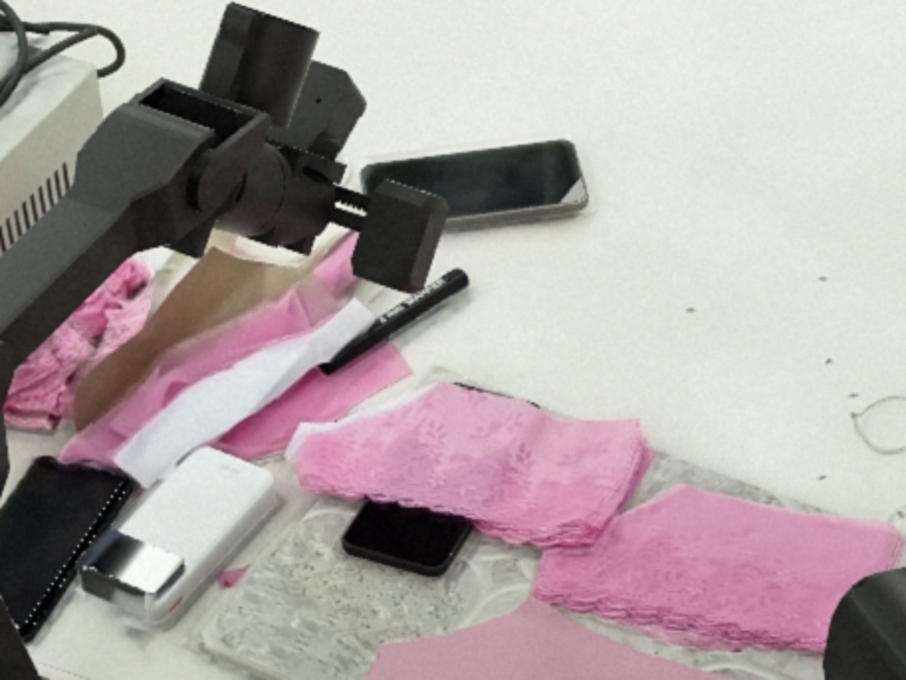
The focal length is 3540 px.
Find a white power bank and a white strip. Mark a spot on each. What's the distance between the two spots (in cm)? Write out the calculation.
White power bank: pixel (173, 536), depth: about 235.9 cm
White strip: pixel (280, 359), depth: about 248.1 cm
Difference across the image: about 12.7 cm
Depth difference = 248.1 - 235.9 = 12.2 cm
Distance = sqrt(difference across the image^2 + depth difference^2) = sqrt(12.7^2 + 12.2^2) = 17.6 cm
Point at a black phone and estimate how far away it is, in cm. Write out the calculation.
Position in the image: (427, 532)
Edges: (351, 521), (459, 551)
Size in the image = sqrt((459 - 351)^2 + (551 - 521)^2) = 112 px
Real size: about 7.9 cm
Distance from the camera = focal length * real size / size in the image = 3540 * 7.9 / 112 = 249.7 cm
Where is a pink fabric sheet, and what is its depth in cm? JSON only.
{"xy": [161, 383], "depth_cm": 245.9}
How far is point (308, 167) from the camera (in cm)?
212.1
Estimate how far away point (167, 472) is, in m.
2.406
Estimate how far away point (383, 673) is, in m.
2.282
